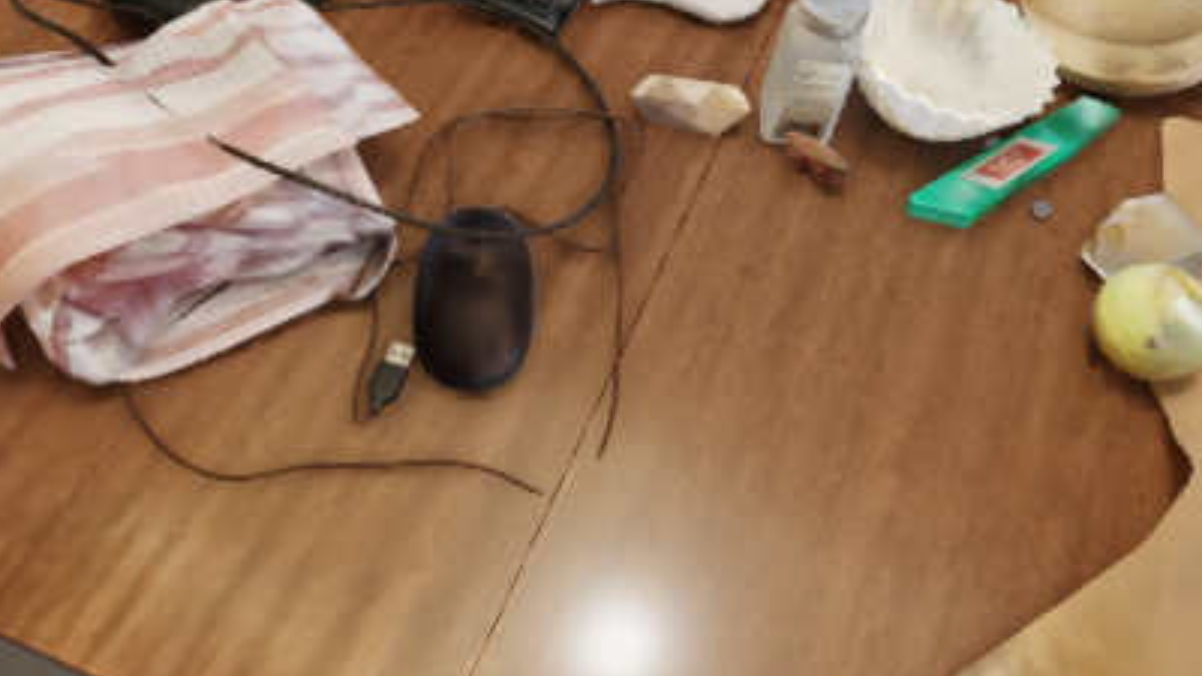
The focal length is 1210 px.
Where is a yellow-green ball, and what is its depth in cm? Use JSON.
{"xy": [1140, 316], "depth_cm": 65.2}
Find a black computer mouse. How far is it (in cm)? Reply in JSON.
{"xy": [470, 298], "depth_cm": 61.9}
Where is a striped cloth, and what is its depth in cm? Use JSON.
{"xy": [148, 205], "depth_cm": 55.5}
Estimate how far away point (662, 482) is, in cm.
60.9
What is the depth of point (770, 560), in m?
0.595
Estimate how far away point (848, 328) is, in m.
0.680
